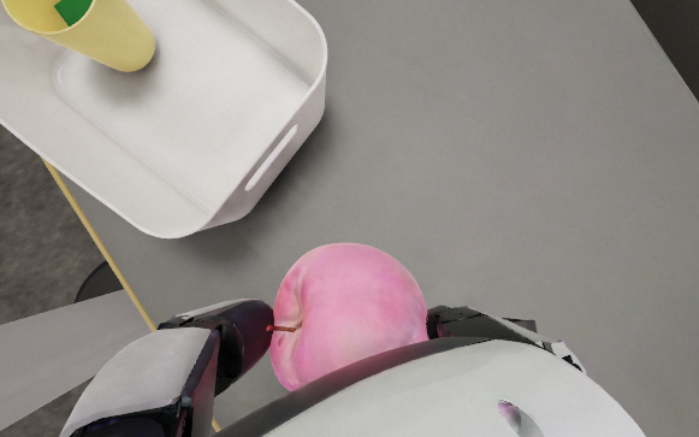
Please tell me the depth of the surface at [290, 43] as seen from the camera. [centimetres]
27.9 centimeters, roughly.
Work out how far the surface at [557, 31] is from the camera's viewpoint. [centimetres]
30.9 centimeters or so.
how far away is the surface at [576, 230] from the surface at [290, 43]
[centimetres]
Approximately 34.4 centimeters.
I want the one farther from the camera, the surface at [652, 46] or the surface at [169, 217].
It's the surface at [652, 46].
